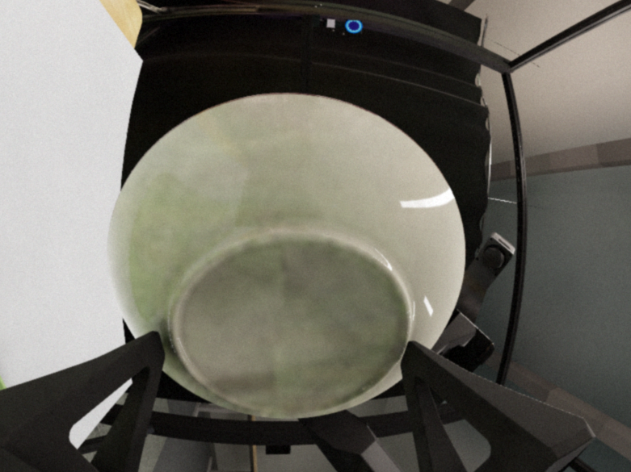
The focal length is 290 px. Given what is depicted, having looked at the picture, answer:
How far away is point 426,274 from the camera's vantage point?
105mm

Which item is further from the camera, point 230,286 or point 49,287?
point 49,287

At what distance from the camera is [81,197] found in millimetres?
242

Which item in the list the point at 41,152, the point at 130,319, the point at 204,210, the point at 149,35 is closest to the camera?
the point at 204,210

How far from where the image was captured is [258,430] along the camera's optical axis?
101.5 centimetres

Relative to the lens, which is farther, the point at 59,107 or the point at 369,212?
the point at 59,107

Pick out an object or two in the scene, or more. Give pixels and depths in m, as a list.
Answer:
- beige plate (228, 212): 0.087 m

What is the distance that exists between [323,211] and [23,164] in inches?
9.93

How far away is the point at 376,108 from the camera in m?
1.350

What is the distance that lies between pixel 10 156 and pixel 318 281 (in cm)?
25.0

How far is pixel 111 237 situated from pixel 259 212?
0.245 feet

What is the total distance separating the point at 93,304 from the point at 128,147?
126.0cm

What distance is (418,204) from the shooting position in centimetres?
10.1

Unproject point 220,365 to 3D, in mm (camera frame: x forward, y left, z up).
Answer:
(106, 39, -53)

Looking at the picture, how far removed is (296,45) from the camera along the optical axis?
1324 millimetres

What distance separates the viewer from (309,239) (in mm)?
87

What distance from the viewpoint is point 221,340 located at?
0.101 m

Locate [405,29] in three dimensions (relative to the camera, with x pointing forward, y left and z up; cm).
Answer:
(106.3, -42.6, 94.9)
